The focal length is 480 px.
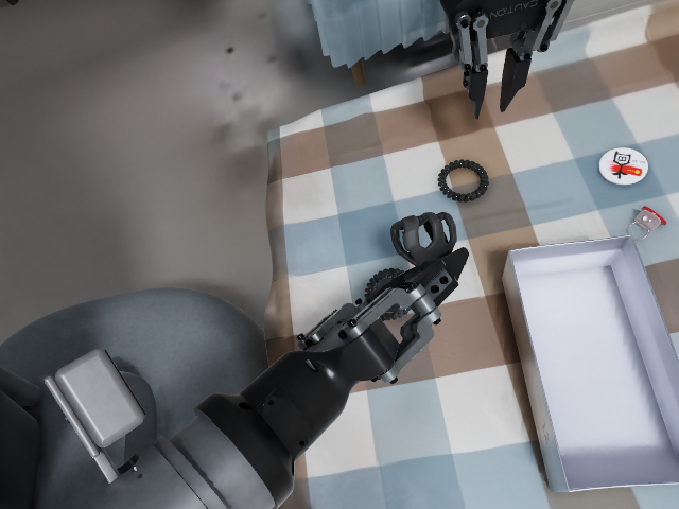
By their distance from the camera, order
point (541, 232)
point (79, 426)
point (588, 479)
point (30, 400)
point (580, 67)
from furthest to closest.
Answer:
point (30, 400), point (580, 67), point (541, 232), point (588, 479), point (79, 426)

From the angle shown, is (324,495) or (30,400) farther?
(30,400)

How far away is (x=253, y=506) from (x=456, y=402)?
0.24m

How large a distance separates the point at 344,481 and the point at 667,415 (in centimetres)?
26.7

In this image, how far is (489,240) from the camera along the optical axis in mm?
482

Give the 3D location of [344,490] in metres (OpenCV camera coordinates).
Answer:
(0.004, 0.205, 0.412)

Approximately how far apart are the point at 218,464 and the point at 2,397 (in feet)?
1.20

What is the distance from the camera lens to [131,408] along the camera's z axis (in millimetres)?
223

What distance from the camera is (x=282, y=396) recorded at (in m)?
0.25

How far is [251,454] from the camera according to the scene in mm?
228

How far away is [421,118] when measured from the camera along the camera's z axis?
56.6cm

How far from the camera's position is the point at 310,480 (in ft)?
1.37

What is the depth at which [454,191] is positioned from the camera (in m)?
0.52

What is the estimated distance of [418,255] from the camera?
13.31 inches

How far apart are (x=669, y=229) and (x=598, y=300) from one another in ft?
0.33

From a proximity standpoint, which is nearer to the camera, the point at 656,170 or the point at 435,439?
the point at 435,439

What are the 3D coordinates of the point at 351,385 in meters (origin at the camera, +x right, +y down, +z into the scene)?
(0.007, 0.074, 0.268)
